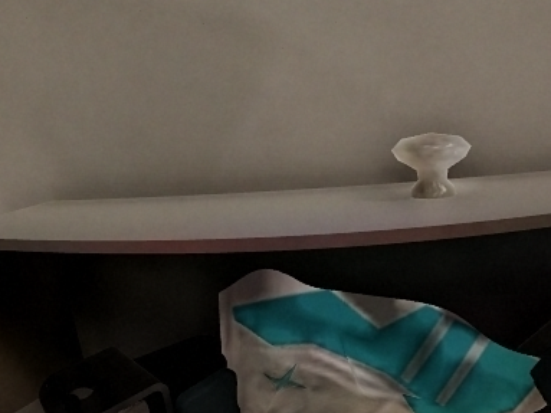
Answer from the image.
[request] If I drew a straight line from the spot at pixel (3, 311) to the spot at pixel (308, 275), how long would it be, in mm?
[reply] ~88 mm
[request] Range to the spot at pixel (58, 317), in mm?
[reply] ~132 mm
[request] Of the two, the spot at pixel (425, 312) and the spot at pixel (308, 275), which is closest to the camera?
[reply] The spot at pixel (425, 312)
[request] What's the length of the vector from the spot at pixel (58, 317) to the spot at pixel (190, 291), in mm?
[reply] ~47 mm
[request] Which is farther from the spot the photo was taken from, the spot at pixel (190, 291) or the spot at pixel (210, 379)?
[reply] The spot at pixel (190, 291)
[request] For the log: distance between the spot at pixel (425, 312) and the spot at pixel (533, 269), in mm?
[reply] ~43 mm
